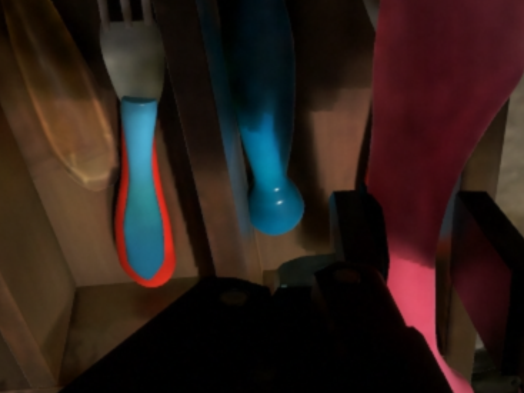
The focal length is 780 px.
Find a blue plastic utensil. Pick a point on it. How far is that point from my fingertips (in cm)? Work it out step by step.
Where the fingertips would meet: at (408, 232), depth: about 17.2 cm
Blue plastic utensil: at (264, 119), depth: about 22.5 cm
Ahead = object depth - fingertip depth = 22.5 - 17.2 = 5.3 cm
Right of the fingertips: about -3.2 cm
Down from the fingertips: about -2.5 cm
Distance = sqrt(ahead^2 + right^2 + down^2) = sqrt(5.3^2 + (-3.2)^2 + (-2.5)^2) = 6.7 cm
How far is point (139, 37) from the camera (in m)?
0.215
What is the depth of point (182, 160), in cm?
25.3
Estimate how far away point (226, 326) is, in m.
0.112
